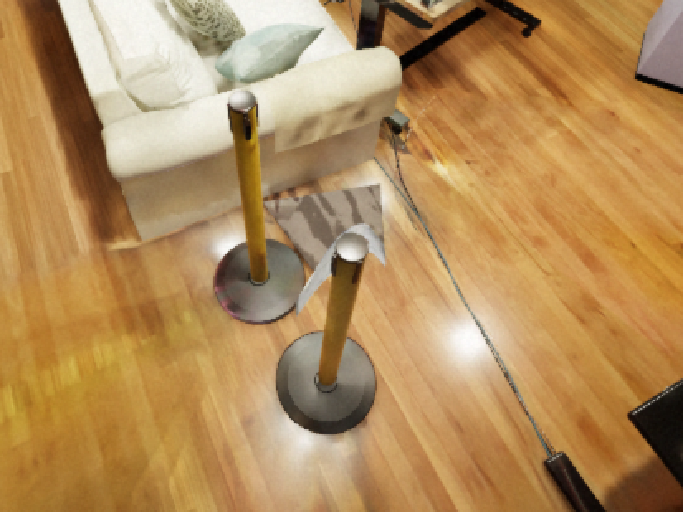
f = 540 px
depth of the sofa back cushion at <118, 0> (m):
1.6
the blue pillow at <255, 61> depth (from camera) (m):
1.7
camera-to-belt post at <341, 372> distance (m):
2.0
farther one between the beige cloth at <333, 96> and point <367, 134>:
point <367, 134>
